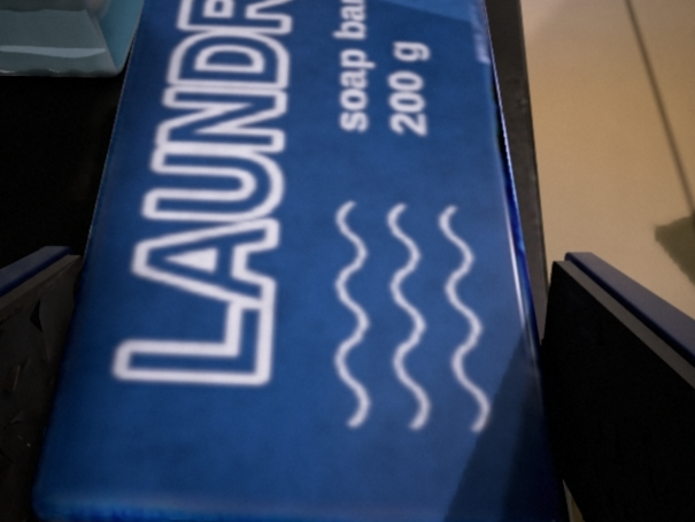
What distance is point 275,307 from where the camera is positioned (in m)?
0.085

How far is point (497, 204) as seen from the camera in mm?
95

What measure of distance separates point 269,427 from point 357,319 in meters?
0.018

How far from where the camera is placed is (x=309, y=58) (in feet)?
0.358

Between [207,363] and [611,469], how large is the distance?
47 mm

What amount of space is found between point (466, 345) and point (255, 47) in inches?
2.44

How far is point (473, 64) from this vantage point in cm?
11.0

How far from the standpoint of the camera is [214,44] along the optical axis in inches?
4.33

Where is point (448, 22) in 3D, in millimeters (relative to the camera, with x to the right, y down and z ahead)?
(18, -41, 115)

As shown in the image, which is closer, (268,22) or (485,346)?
(485,346)

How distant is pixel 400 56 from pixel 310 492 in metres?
0.072

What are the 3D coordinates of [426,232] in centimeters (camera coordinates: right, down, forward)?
(1.1, -0.4, 9.2)

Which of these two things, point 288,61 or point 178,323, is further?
point 288,61

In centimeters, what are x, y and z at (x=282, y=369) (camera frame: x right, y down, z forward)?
(-0.8, 1.3, 8.0)

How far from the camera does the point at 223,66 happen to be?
0.107 m

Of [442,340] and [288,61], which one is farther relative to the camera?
[288,61]

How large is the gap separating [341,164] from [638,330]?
0.161 ft

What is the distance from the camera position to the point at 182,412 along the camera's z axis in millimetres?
77

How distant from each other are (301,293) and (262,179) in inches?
0.78

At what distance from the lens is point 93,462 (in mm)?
73

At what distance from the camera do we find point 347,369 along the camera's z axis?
0.080 m
